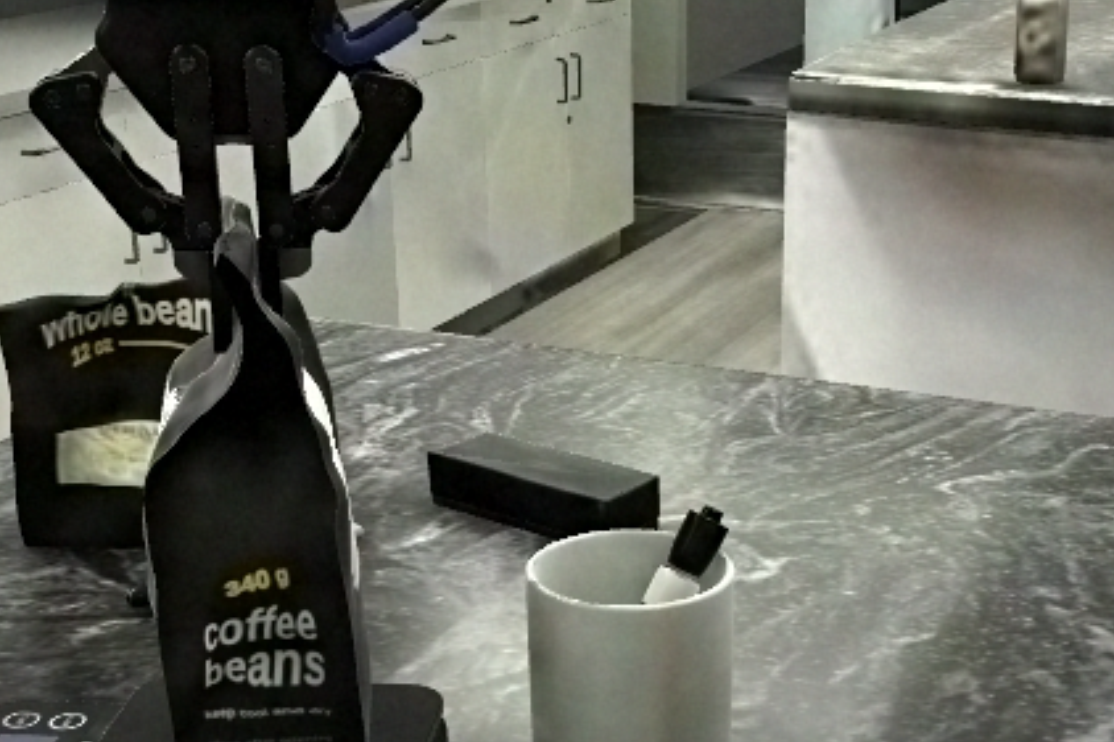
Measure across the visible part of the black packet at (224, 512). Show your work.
Real span ≈ 6.9 cm
Opposite edges: (142, 523), (348, 497)
Span in the image = √((348 − 142)² + (523 − 497)²) = 208 px
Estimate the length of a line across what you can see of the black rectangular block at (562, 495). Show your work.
Real span ≈ 13.4 cm
Opposite edges: (428, 461), (659, 520)
Span in the image = √((659 − 428)² + (520 − 461)²) = 238 px
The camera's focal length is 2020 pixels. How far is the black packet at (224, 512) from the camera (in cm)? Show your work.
Depth = focal length × real span / span in the image = 2020 × 6.9 / 208 = 67.0 cm
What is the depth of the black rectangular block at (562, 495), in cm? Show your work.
Depth = focal length × real span / span in the image = 2020 × 13.4 / 238 = 113.7 cm
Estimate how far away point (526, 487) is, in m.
1.067
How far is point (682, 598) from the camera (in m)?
0.793
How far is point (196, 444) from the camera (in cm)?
68.7
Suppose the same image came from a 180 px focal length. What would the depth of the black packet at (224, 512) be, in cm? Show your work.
Depth = focal length × real span / span in the image = 180 × 6.9 / 208 = 6.0 cm
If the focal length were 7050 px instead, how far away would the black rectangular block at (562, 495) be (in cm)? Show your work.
Depth = focal length × real span / span in the image = 7050 × 13.4 / 238 = 396.9 cm
